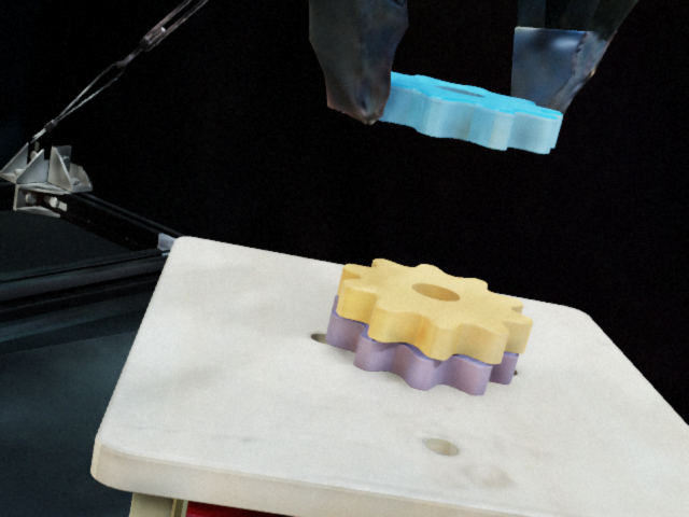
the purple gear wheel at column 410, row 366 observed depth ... 0.230 m.
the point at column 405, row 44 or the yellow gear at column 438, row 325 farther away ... The point at column 405, row 44.
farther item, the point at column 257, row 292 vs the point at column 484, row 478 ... The point at column 257, row 292.
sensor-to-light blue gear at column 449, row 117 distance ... 0.208 m.
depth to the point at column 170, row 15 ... 0.589 m.
